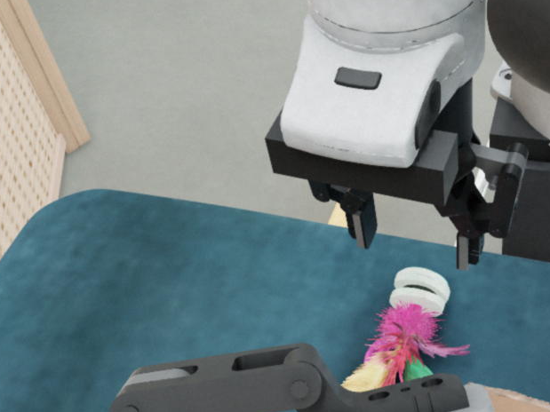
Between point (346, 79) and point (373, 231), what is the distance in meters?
0.21

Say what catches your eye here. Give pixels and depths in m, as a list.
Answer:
- feathered shuttlecock (423, 299): 0.587 m

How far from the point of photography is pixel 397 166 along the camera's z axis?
0.38 metres

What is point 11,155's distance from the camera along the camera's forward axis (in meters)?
1.58

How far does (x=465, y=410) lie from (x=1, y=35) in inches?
60.92

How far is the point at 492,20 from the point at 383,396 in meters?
0.14

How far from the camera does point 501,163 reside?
47.0 centimetres

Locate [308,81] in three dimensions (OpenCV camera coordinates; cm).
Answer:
(1.6, -5.8, 39.7)

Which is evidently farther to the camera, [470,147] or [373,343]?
[373,343]

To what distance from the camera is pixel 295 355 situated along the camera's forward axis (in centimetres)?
24.9

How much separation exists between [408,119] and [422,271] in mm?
239

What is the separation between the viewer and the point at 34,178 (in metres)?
1.68

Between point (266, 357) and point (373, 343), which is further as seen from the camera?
point (373, 343)

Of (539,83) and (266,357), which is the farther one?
(539,83)

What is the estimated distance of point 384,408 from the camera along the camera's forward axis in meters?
0.24

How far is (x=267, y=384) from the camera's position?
23.8 centimetres

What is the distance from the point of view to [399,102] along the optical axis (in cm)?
37.8

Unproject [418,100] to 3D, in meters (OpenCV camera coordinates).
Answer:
(0.064, -0.047, 0.377)
